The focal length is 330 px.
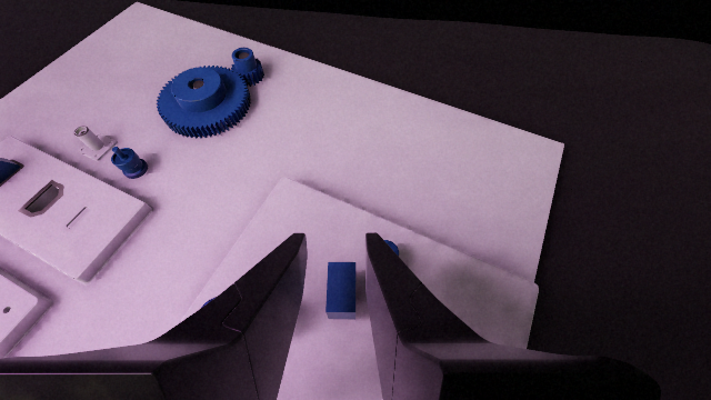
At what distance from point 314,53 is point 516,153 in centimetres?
18.0

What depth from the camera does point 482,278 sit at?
16.4 cm

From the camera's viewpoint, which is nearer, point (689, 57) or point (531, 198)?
point (531, 198)

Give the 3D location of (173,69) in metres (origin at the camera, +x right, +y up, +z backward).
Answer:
(-0.143, 0.103, -0.259)

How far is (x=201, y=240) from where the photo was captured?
0.188m

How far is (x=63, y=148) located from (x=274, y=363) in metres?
0.236

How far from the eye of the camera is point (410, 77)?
0.868ft

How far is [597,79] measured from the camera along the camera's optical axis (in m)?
0.263

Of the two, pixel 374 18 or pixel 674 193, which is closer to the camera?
pixel 674 193

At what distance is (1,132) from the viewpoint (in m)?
0.227

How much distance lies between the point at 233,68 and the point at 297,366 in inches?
8.21

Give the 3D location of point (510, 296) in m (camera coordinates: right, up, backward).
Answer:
(0.075, -0.047, -0.160)

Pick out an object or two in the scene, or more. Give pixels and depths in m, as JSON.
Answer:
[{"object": "blue rectangular block", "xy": [340, 300], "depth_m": 0.133}, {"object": "small blue stepped cylinder", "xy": [126, 157], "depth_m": 0.200}, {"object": "large blue gear", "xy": [199, 117], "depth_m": 0.221}]

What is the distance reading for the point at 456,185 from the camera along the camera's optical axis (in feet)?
0.678

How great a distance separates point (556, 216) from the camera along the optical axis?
0.204 m

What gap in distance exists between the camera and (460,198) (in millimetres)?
202

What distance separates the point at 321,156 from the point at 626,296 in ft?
0.635

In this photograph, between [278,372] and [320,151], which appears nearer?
[278,372]
